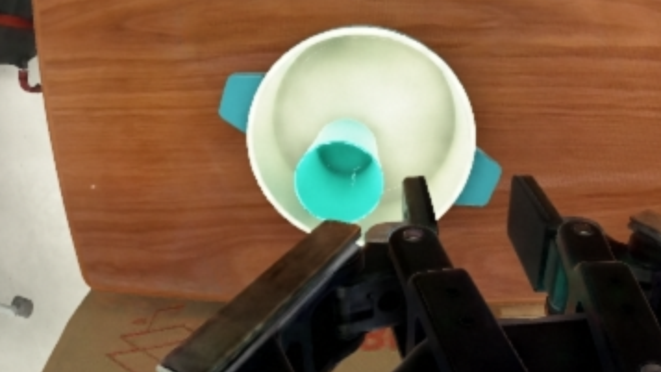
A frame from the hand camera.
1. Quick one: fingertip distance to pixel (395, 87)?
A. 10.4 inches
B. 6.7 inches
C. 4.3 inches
B
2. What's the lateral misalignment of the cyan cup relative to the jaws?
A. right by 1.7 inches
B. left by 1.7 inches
B
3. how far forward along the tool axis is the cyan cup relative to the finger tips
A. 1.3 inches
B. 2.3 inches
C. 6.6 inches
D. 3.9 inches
C
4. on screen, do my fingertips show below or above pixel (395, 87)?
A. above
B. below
B
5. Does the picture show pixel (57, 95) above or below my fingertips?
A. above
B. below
A
